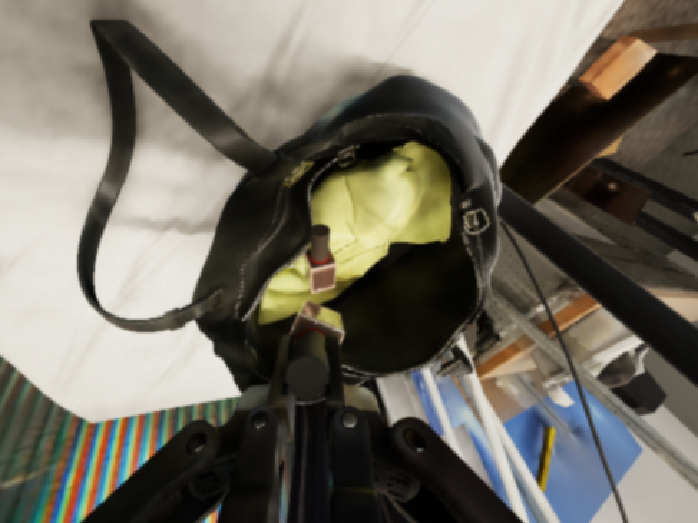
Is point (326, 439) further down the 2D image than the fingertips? Yes.
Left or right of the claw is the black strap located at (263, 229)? My answer: left.
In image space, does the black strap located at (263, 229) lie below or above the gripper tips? In the image, the black strap located at (263, 229) is above the gripper tips.
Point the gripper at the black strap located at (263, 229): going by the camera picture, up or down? Up, toward the black strap located at (263, 229).
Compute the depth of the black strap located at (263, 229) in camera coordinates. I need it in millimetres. I'd say 212 mm.
